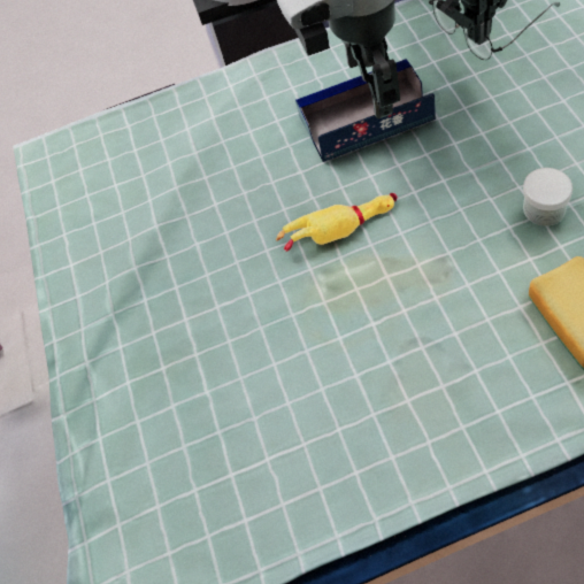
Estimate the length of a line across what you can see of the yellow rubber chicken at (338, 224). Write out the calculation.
Physical size ≈ 4.0 cm
Edges: (332, 205), (342, 237)
Size in pixels = √((342 - 332)² + (237 - 205)²) = 34 px
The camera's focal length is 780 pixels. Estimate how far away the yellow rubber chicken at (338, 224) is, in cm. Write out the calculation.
Depth = focal length · physical size / size in pixels = 780 · 4.0 / 34 = 91.8 cm
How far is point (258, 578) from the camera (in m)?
0.726
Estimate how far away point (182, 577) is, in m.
0.734
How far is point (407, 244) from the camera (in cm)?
92.2
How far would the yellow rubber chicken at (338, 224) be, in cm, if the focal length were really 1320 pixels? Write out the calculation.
Depth = focal length · physical size / size in pixels = 1320 · 4.0 / 34 = 155.3 cm
